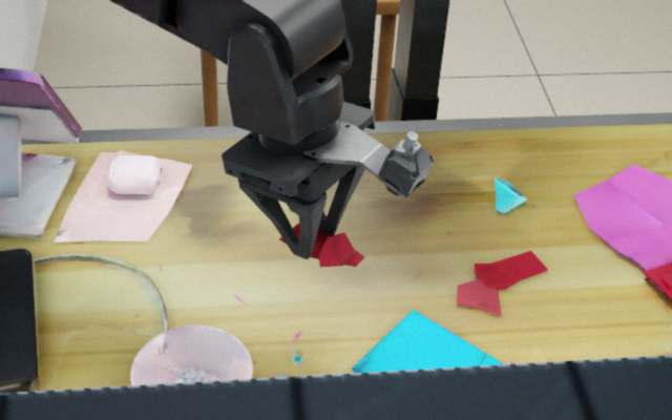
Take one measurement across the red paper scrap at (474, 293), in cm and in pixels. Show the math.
Physical size: about 3.9 cm
Opposite edges: (456, 288), (499, 300)
Size in the image = sqrt((499 - 456)^2 + (300 - 288)^2) = 45 px
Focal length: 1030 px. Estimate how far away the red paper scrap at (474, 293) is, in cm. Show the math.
Depth = focal length * physical size / size in the image = 1030 * 3.9 / 45 = 89.3 cm
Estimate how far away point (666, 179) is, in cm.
101.5
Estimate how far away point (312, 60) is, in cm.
67.2
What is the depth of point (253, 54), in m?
0.656
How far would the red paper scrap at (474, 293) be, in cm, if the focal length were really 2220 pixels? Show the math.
Depth = focal length * physical size / size in the image = 2220 * 3.9 / 45 = 192.4 cm
